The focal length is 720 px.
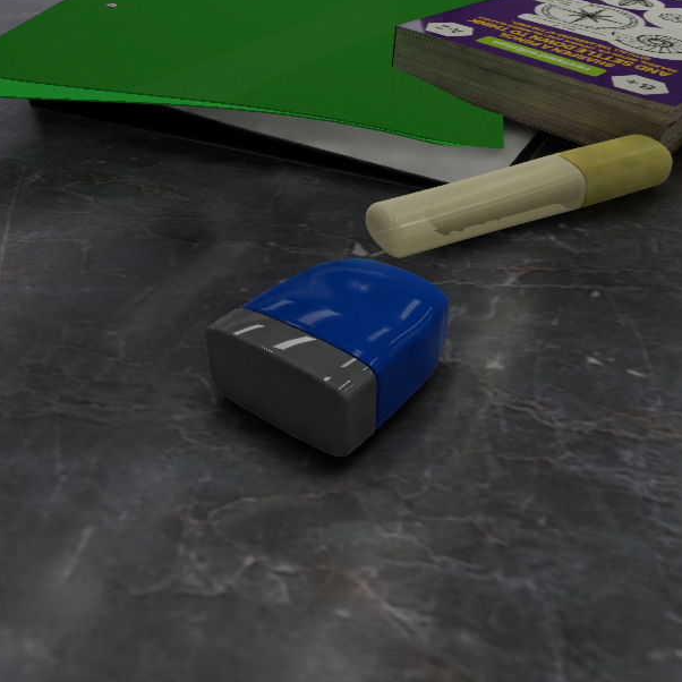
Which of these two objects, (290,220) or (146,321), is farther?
(290,220)

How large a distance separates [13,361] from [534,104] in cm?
22.4

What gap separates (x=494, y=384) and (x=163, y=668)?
103mm

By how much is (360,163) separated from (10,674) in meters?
0.22

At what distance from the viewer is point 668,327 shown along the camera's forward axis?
20.3 cm

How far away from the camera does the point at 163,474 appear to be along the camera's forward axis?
16.2 centimetres

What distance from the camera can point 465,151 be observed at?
0.950 ft

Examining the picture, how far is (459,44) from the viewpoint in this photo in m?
0.31

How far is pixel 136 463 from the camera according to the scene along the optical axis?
0.16m

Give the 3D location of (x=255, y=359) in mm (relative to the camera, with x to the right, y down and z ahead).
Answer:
(-19, 4, 162)

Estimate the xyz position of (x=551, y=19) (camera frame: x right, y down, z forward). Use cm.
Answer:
(10.2, -15.5, 34.8)

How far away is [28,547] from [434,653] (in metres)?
0.08

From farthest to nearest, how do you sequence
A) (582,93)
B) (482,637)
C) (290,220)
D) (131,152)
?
(131,152) > (582,93) > (290,220) > (482,637)

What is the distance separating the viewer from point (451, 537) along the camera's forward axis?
147 mm

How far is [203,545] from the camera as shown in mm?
146

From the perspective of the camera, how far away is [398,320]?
0.17 m

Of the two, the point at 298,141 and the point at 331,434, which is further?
the point at 298,141
